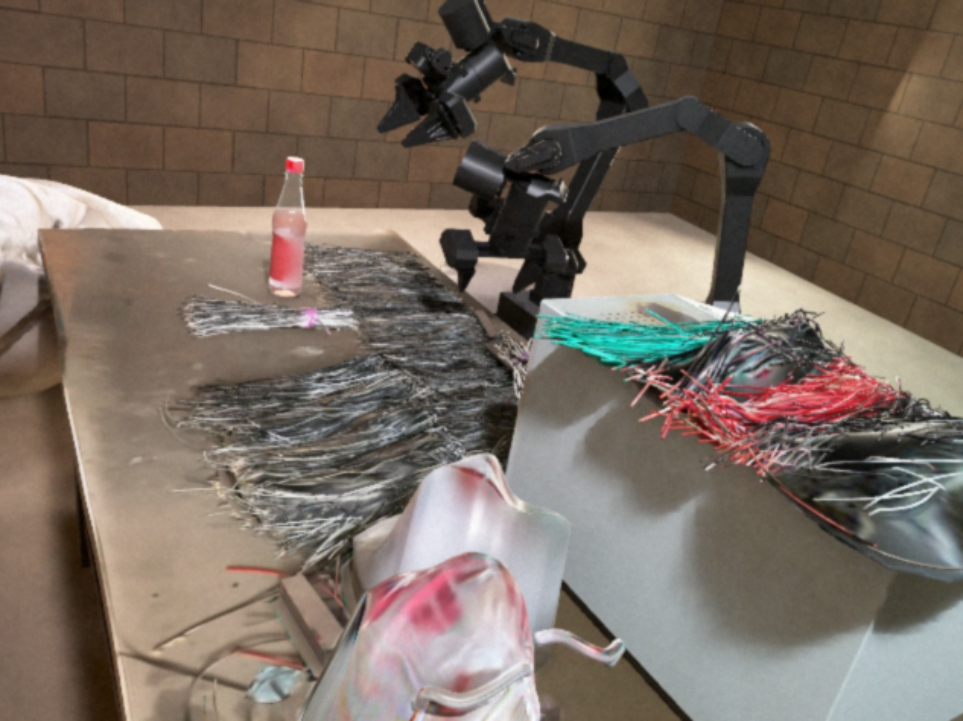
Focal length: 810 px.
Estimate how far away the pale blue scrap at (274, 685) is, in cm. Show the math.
Physical size ≈ 3.6 cm
Opposite edges: (249, 685), (299, 685)
Size in pixels = 299 − 249 = 50 px
Depth = focal length × physical size ÷ size in pixels = 810 × 3.6 ÷ 50 = 58.3 cm
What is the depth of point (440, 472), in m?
0.647
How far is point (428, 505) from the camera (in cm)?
64.7
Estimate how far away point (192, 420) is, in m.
0.922
